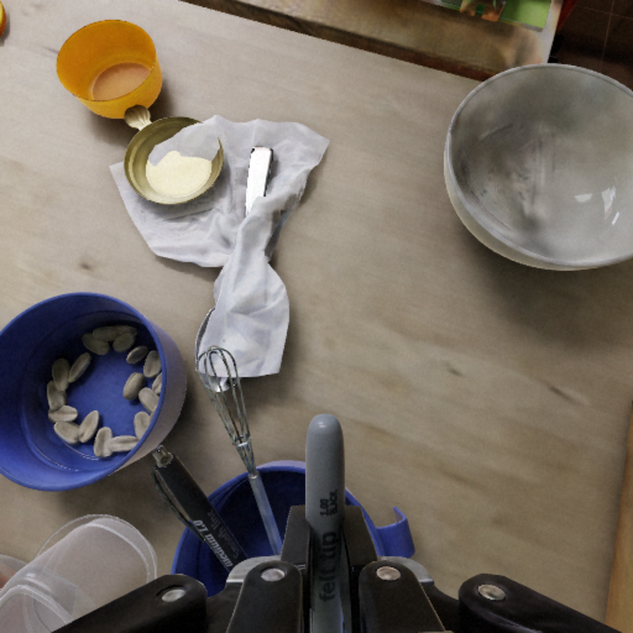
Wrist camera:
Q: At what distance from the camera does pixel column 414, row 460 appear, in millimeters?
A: 233 mm
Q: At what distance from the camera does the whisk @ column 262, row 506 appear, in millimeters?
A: 185 mm
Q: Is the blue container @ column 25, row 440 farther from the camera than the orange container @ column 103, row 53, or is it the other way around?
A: the orange container
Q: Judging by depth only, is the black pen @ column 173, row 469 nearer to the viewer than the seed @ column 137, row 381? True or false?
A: true
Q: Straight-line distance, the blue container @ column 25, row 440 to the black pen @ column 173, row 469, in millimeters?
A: 120 mm
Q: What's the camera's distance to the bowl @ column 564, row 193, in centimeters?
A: 26.3 cm
